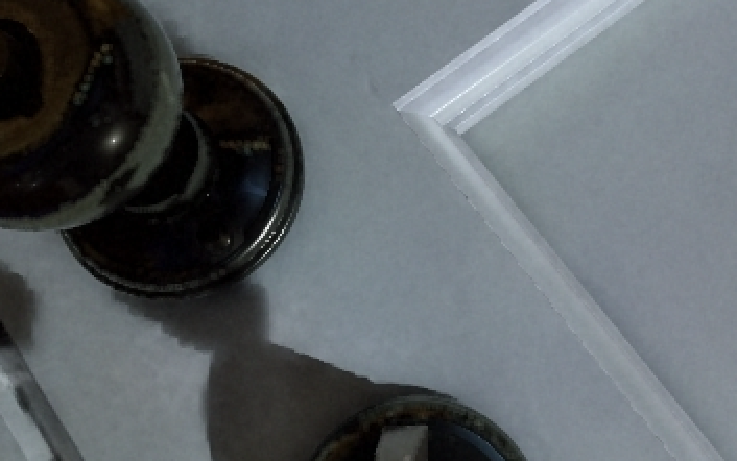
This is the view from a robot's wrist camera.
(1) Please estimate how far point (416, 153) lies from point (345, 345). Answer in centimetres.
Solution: 5.6
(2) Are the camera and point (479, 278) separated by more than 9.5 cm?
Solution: yes
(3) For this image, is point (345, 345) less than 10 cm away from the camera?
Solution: no
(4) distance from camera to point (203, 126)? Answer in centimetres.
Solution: 14.8
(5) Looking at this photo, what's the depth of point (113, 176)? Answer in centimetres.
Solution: 10.6
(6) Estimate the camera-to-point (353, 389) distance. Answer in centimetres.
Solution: 14.1
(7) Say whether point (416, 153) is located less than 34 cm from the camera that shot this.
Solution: yes
